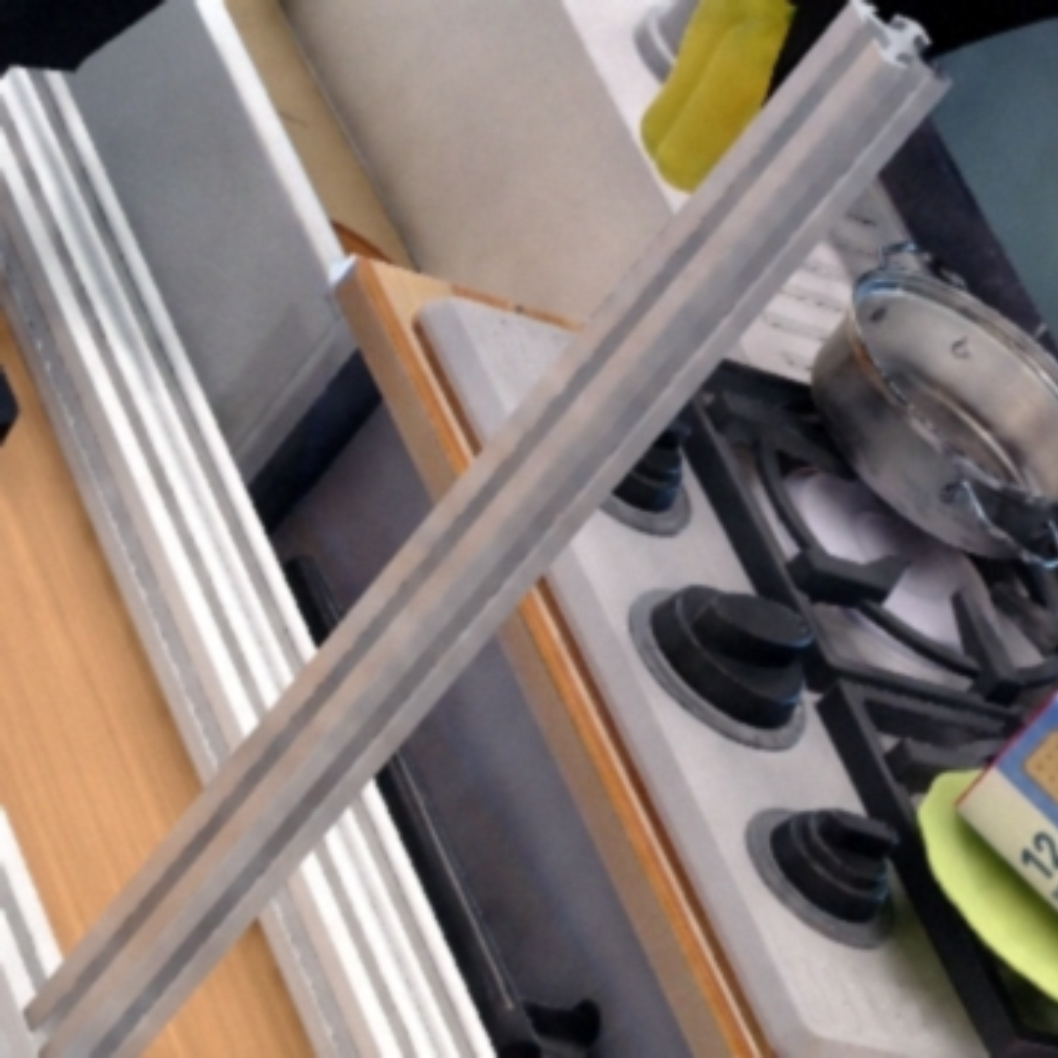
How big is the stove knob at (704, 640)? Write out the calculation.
Physical span ~ 4.8 cm
Edge pixels: (650, 619), (804, 681)
Apparent span = sqrt((804 - 650)**2 + (681 - 619)**2) = 166 px
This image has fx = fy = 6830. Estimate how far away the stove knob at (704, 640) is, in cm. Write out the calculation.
Depth = focal length * physical span / apparent span = 6830 * 4.8 / 166 = 197.5 cm
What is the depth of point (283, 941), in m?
1.668
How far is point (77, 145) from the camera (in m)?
1.862
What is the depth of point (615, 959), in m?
1.833
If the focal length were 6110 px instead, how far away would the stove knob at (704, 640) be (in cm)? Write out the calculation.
Depth = focal length * physical span / apparent span = 6110 * 4.8 / 166 = 176.7 cm
